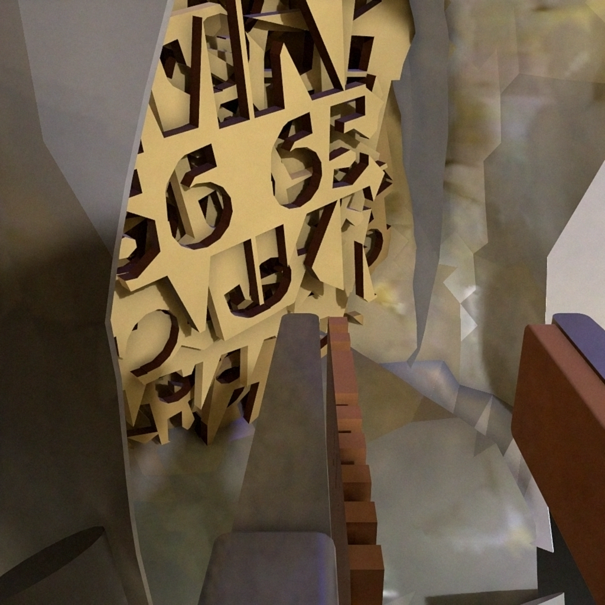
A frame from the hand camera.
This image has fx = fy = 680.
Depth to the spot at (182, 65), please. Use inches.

4.8 inches

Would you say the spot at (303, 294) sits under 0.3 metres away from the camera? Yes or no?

Yes

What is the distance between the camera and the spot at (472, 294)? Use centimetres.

20.9 centimetres

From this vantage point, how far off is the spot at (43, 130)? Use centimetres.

3.9 centimetres

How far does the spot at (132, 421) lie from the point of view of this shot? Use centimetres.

15.9 centimetres

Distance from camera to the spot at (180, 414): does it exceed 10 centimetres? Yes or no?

Yes

